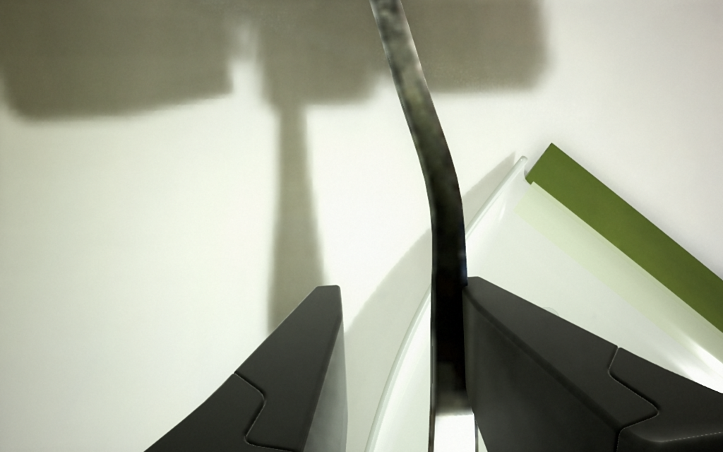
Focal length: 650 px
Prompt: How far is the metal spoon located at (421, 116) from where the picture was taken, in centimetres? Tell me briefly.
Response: The metal spoon located at (421, 116) lies at roughly 10.0 centimeters from the camera.

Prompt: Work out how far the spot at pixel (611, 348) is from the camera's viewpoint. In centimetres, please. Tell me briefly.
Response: The spot at pixel (611, 348) lies at roughly 7.6 centimeters from the camera.

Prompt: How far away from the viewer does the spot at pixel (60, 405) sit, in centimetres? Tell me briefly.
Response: From the viewpoint of this photo, the spot at pixel (60, 405) is 17.7 centimeters away.

